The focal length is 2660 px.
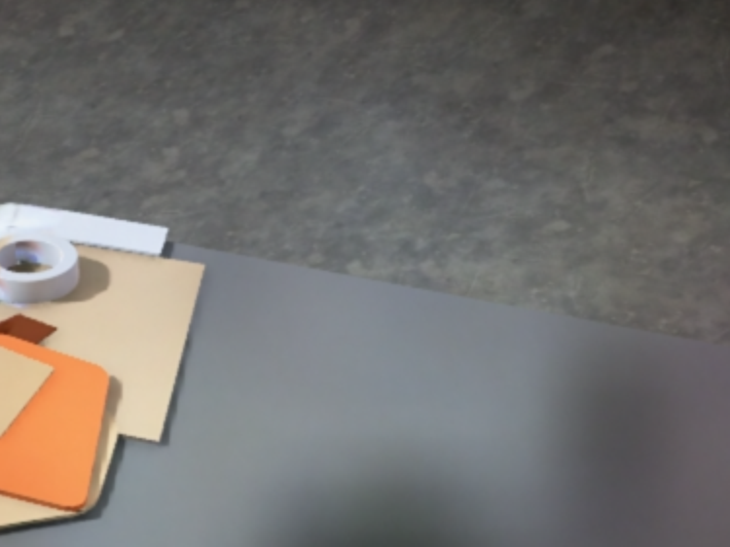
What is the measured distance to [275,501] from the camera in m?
2.097

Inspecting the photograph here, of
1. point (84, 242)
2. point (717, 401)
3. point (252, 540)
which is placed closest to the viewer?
point (252, 540)

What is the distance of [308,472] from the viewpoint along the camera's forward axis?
7.003 ft

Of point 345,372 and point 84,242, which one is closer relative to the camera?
point 345,372

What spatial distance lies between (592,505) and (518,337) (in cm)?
25.9

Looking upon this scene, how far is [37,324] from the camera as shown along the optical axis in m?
2.313

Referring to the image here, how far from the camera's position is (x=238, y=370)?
226.6cm

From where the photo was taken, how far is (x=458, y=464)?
215.1cm

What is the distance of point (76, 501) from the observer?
206.9cm

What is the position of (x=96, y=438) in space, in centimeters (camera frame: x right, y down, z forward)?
(-21.7, 13.4, 214.4)

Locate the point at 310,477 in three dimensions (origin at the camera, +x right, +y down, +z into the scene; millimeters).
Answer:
(-44, 163, 2127)

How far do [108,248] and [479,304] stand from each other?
35.0 centimetres

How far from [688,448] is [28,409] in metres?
0.540

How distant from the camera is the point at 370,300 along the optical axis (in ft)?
7.794

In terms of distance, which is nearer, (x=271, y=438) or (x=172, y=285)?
(x=271, y=438)

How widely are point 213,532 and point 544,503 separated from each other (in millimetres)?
264

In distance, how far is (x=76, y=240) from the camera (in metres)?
2.443
